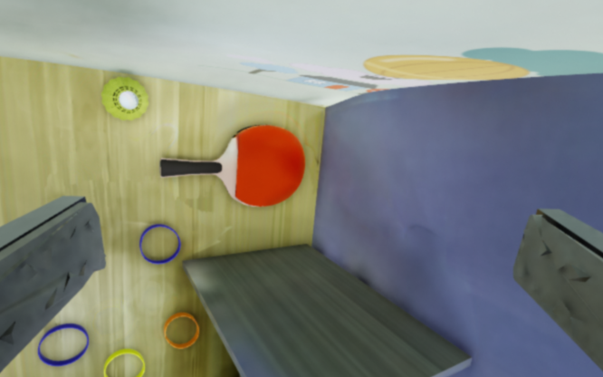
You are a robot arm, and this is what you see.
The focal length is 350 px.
Estimate the camera's range to the red ping pong paddle at column 257, row 173. (Unit: metres)
Answer:
Around 0.644m.
Estimate the camera's range to the dark blue wristband at column 65, row 326. (Unit: metres)
Answer:
Around 0.547m.
Estimate the camera's range to the spot at pixel column 360, row 94. (Unit: metres)
Answer:
Around 0.584m.
Estimate the camera's range to the spot at pixel column 293, row 373. (Unit: metres)
Answer:
Around 0.371m.
Estimate the camera's range to the gray rack at column 323, row 366. (Unit: metres)
Answer:
Around 0.385m.
Estimate the camera's range to the yellow wristband at column 138, row 376. (Unit: metres)
Answer:
Around 0.626m.
The dark blue wristband at column 65, row 326 and the gray rack at column 323, row 366: distance, in metres?
Answer:
The distance is about 0.421m.
What's the range from the camera to the orange wristband at column 184, row 314, in metres?
Answer:
0.642m or so.
